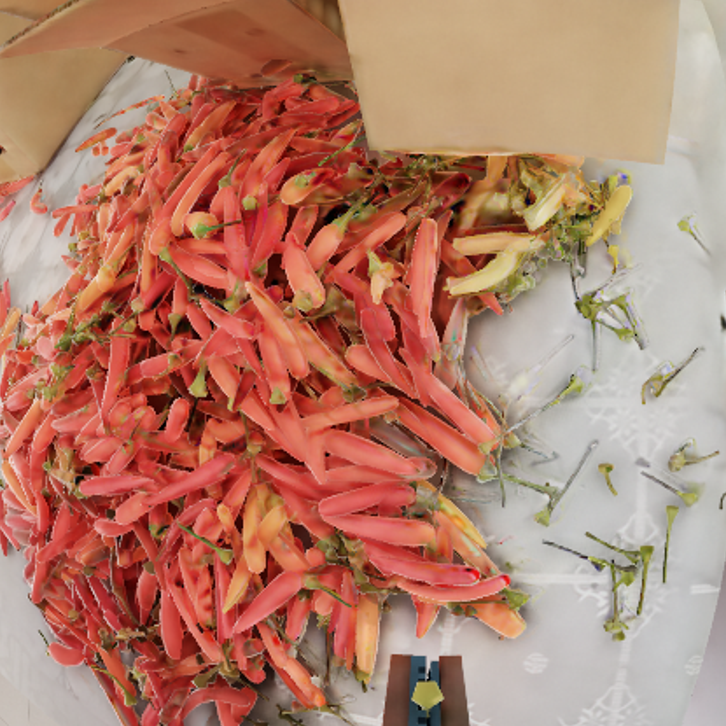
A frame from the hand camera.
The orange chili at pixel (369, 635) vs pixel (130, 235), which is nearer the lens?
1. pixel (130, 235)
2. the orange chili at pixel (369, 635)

2

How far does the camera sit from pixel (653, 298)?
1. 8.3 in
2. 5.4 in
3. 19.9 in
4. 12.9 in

1

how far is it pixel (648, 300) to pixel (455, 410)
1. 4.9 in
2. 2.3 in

1

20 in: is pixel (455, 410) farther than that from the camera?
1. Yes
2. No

2

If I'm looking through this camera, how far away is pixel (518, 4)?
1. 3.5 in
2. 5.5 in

2

